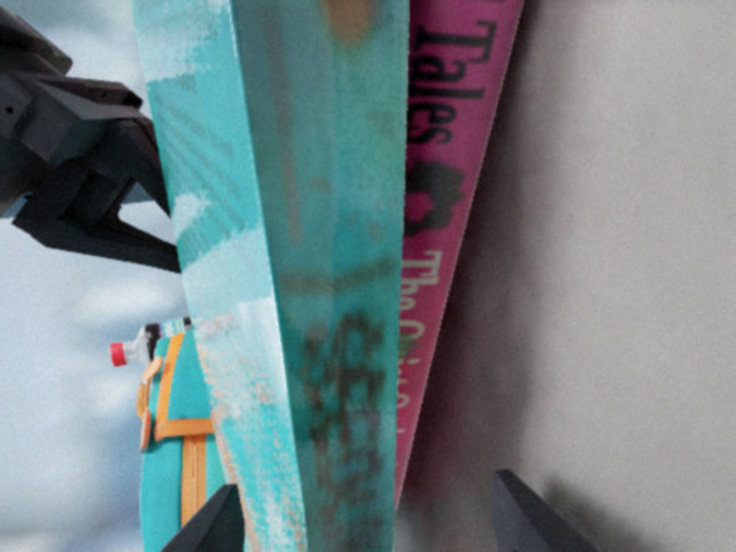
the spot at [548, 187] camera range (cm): 9
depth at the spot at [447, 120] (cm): 10
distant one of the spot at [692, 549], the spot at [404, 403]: spot at [404, 403]
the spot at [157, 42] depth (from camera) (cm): 14
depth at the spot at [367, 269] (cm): 8
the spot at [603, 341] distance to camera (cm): 9
